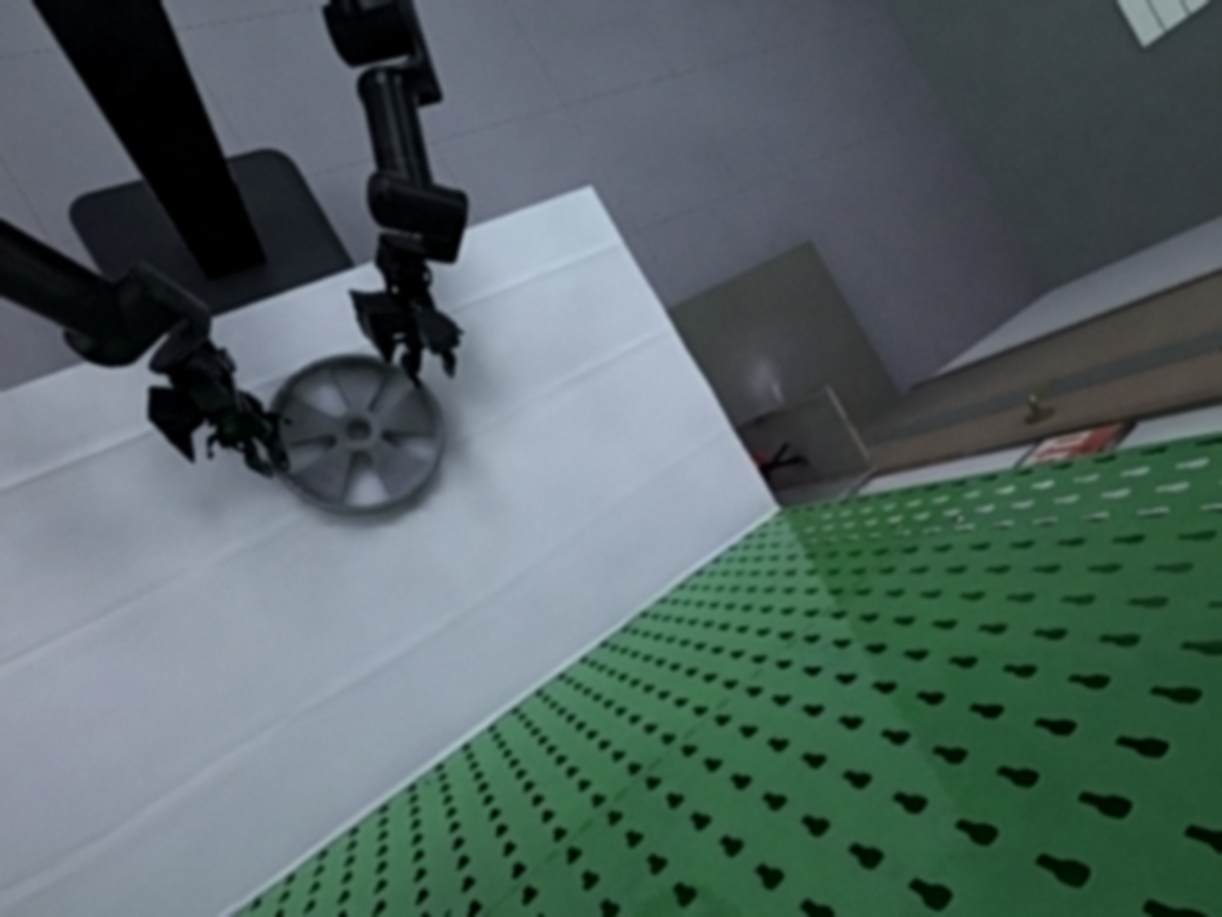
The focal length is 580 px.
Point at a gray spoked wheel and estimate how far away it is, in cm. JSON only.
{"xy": [413, 413], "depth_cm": 108.0}
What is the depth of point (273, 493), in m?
0.991
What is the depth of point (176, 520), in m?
0.936
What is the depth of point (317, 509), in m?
1.010
